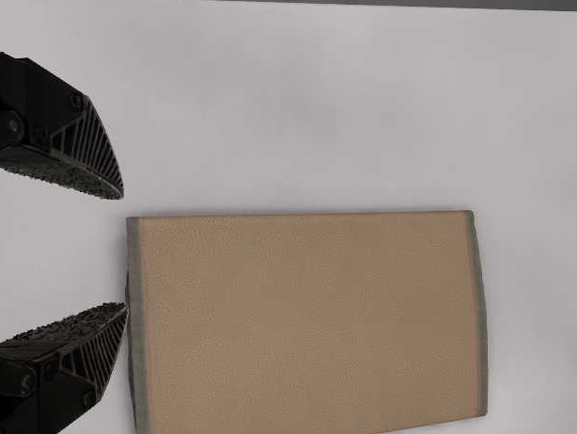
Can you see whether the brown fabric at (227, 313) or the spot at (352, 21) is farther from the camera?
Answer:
The spot at (352, 21).
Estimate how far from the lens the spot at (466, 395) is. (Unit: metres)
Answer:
0.401 m.
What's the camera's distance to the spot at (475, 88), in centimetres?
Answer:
49.2 cm.
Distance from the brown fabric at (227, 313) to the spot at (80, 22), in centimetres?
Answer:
28.8 cm.
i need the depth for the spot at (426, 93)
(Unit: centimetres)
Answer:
47.1 cm.
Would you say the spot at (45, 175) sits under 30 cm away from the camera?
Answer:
Yes.
